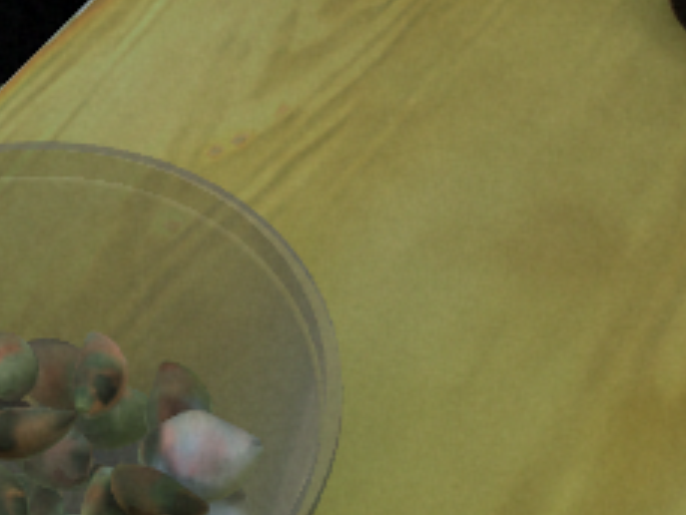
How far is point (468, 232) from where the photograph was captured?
40.7cm

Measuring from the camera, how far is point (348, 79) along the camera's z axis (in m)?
0.452

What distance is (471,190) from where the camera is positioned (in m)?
0.419

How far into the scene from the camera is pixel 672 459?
14.01 inches

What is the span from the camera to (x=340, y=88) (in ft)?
1.472

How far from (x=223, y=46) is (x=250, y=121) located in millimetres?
39

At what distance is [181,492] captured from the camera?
0.935 feet

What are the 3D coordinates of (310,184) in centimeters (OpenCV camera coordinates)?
(-1.1, -2.3, 41.8)

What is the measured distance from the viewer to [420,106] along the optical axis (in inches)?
17.47

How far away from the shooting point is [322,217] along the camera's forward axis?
409 mm

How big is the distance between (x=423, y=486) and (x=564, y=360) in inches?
2.29

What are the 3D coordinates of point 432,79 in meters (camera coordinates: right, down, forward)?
(0.029, -0.059, 0.453)

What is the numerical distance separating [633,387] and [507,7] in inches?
6.50

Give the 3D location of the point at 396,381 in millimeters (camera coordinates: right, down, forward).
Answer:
(14, 34, 369)

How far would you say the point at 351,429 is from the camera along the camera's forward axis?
0.358 meters
